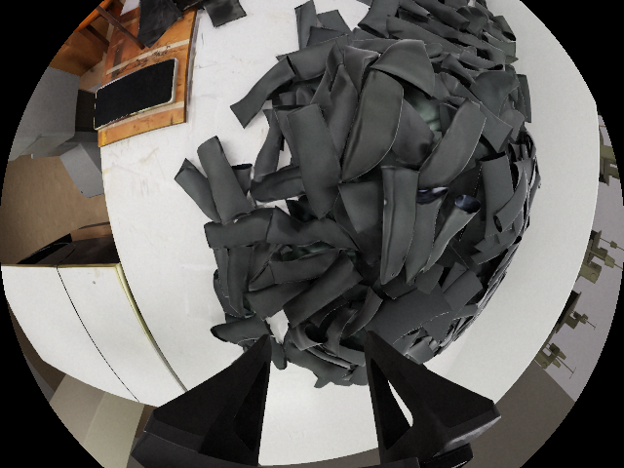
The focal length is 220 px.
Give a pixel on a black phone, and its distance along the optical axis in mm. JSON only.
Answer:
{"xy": [110, 97], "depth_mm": 178}

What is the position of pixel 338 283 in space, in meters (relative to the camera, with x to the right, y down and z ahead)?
(0.032, 0.058, 0.249)

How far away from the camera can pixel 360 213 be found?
200 millimetres

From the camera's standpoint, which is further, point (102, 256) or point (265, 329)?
point (102, 256)

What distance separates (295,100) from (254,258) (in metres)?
0.22

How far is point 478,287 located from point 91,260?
1.12m

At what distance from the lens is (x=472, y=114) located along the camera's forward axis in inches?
5.18

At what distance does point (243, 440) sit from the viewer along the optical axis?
2.42 inches

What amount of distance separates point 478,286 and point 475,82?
0.958ft

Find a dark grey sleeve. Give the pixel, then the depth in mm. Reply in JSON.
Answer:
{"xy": [257, 95], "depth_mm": 226}

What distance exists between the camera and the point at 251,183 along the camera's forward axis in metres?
0.27

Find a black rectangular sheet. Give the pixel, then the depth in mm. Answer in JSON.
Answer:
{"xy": [231, 8], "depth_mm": 183}

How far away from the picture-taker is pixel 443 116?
0.15m

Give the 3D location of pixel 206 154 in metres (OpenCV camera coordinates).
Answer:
(-0.132, -0.099, 0.234)

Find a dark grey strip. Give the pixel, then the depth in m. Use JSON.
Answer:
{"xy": [305, 17], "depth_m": 0.203}

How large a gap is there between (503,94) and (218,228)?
464 millimetres

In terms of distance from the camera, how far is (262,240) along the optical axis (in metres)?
0.29

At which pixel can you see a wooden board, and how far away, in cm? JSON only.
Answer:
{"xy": [174, 39], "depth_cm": 18.1}

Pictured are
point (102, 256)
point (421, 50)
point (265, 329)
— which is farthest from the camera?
point (102, 256)

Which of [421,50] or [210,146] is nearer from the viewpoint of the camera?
[421,50]

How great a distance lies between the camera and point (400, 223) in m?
0.18

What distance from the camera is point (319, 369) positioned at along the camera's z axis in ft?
1.19
